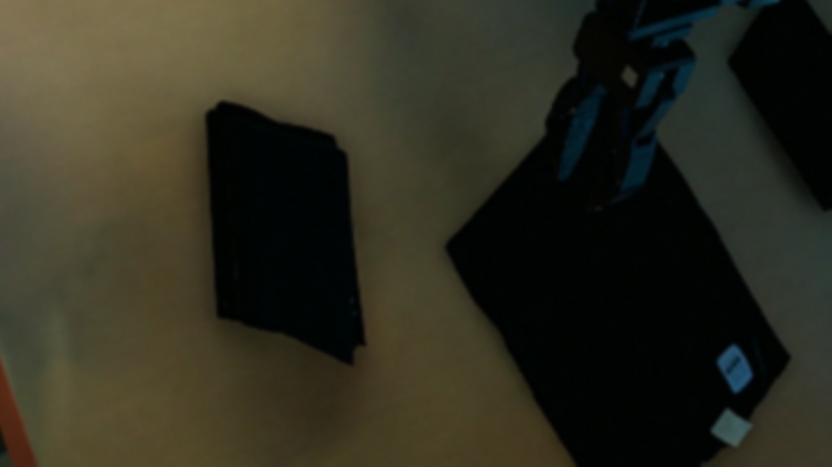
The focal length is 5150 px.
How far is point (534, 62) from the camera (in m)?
4.420
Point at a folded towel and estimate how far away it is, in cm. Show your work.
Pixel: (304, 192)
Edges: (283, 132), (303, 343)
Size in the image = sqrt((303 - 283)^2 + (343 - 132)^2) = 212 px
True size ≈ 17.6 cm
Distance = focal length * true size / size in the image = 5150 * 17.6 / 212 = 427.5 cm
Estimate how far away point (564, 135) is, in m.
4.131
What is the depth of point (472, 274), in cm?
428.2
